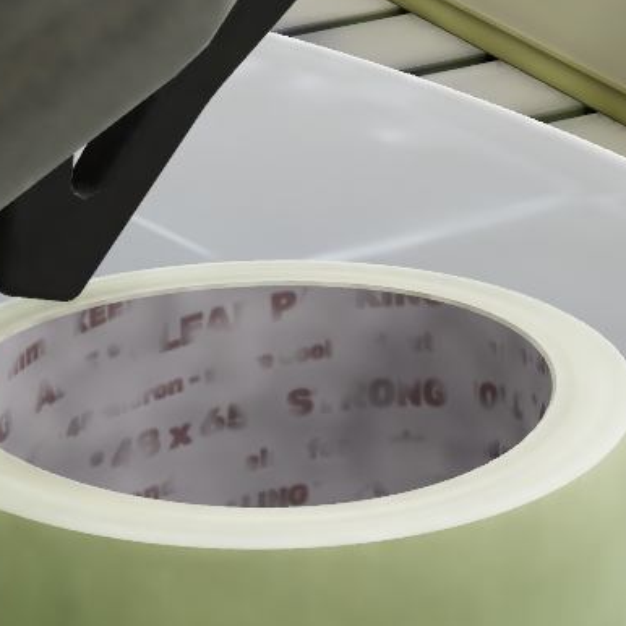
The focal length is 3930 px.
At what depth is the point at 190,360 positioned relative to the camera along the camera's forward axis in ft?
1.776

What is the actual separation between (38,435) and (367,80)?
0.888 ft

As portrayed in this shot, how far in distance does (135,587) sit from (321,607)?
0.87 inches

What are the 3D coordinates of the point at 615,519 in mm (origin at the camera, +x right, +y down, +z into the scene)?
(38, 26, 489)

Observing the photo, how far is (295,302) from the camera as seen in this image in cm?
54.0

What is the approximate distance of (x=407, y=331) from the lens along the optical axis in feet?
1.763

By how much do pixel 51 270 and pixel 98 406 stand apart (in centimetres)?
3.0

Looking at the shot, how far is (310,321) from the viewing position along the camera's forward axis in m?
0.541

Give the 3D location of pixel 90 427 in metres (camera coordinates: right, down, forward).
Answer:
(-0.031, 0.016, 0.538)

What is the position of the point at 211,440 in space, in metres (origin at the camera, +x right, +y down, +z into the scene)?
(-0.014, 0.018, 0.546)

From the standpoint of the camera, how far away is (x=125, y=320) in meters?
0.536

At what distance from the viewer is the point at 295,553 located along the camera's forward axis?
0.459 meters

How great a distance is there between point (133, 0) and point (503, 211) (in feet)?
1.580

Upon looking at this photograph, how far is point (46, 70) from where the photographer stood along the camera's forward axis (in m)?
0.235

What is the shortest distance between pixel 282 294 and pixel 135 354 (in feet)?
0.072

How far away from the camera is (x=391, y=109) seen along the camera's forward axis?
2.534ft

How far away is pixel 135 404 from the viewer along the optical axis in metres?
0.541
